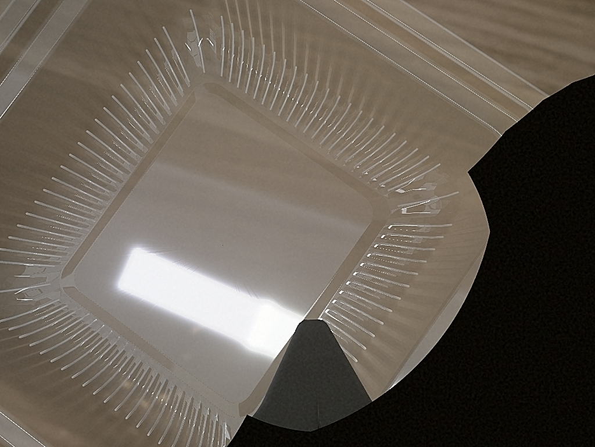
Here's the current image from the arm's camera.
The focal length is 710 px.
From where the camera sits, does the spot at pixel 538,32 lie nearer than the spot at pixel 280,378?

No

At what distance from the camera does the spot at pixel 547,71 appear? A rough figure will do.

Approximately 19cm

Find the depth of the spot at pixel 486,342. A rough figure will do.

Approximately 2cm

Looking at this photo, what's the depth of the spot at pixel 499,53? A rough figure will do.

Approximately 19cm

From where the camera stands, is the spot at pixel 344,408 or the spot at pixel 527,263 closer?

The spot at pixel 527,263

